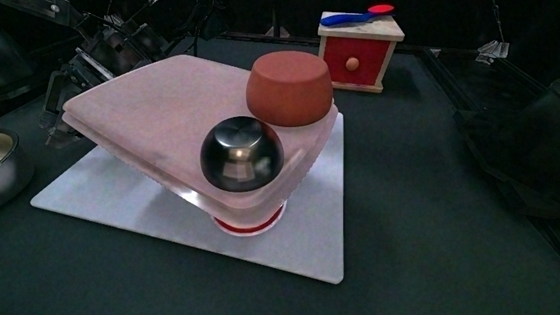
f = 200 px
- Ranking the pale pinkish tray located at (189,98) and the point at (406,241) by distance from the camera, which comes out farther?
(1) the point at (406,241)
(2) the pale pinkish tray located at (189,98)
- (1)
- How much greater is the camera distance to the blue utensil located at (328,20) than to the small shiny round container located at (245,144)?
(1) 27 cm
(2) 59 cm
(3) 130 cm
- (1)
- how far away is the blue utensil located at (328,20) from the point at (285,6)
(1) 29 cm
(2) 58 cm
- (1)
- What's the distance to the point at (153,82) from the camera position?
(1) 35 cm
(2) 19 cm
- (2)
